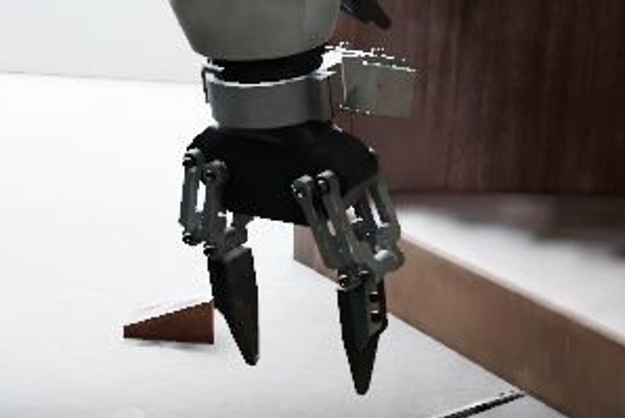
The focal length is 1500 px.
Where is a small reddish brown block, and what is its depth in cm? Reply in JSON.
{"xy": [170, 316], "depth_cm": 104.3}
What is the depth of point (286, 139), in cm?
65.6
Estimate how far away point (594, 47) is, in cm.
144.5
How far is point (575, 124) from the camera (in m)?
1.461
